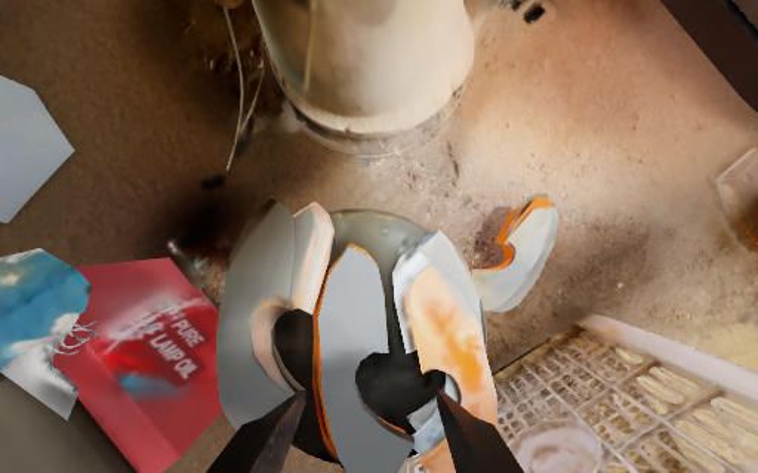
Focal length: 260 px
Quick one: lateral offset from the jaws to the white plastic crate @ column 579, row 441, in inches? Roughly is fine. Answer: 8 inches to the right
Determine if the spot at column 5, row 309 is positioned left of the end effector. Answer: Yes
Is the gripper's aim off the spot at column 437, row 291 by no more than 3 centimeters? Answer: No
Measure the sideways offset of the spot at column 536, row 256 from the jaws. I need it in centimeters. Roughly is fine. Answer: 21 centimeters to the right
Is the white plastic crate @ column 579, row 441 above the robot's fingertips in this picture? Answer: No
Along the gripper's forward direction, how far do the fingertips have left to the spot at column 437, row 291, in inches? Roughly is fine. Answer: About 2 inches
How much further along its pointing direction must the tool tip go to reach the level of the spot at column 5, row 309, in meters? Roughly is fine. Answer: About 0.08 meters
